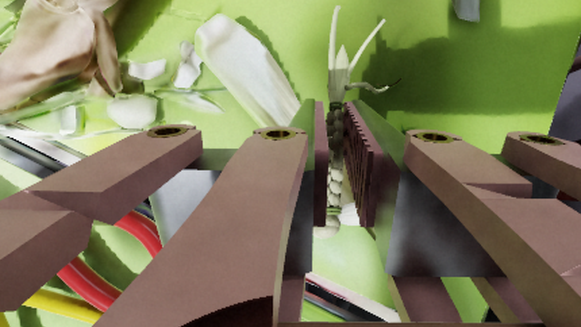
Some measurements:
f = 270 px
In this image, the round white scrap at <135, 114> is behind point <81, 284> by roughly 0.025 m.
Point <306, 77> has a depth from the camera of 0.187 m.
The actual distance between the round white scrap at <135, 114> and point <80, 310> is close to 0.116 m.
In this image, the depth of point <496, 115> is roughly 0.167 m.
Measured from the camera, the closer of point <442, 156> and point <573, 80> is point <442, 156>.
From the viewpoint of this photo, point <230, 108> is 0.190 m away.
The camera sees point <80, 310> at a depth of 0.161 m.
